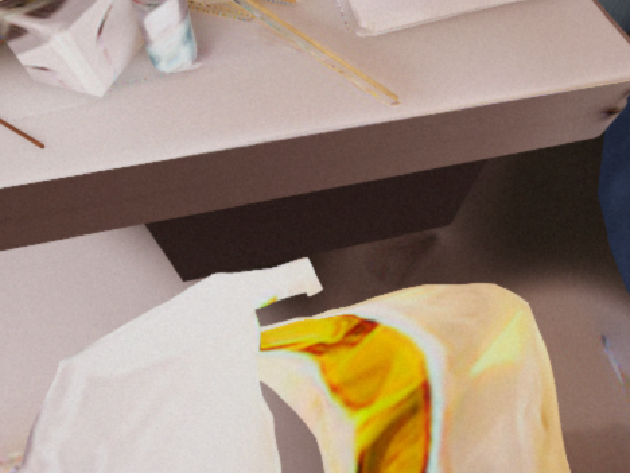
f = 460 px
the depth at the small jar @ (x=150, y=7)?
36.2 cm
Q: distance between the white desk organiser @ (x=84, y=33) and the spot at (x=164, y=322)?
24.5 cm
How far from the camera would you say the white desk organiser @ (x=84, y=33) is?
36.2 cm
